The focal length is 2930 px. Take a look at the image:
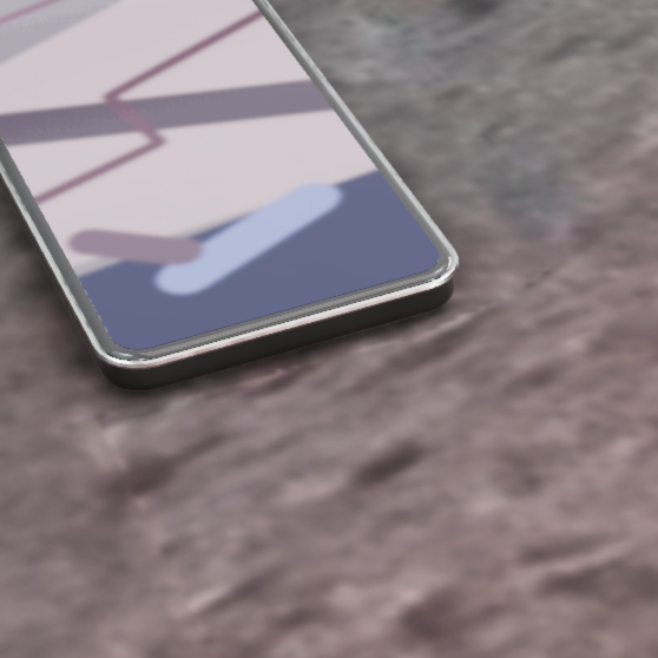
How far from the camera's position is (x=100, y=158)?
24.47 inches

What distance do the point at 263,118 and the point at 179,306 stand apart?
0.07m

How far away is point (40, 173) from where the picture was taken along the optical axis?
2.027 ft

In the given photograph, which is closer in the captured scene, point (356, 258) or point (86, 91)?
point (356, 258)

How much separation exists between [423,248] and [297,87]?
0.07 meters

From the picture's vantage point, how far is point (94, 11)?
2.204ft

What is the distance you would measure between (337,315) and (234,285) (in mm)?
22

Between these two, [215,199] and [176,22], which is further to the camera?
[176,22]

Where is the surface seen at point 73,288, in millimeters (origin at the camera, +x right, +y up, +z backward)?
(-51, 8, -584)

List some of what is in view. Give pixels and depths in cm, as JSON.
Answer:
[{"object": "phone", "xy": [85, 73], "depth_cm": 65.0}]

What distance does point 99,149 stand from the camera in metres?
0.62

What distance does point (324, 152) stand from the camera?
2.031 ft

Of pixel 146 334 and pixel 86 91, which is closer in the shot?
pixel 146 334

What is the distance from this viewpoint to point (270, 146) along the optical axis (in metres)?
0.62

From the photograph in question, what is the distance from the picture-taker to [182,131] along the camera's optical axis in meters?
0.63

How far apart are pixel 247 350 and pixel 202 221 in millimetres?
40

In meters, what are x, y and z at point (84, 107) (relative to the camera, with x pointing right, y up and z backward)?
(-0.053, 0.048, -0.638)

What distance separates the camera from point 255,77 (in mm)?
645
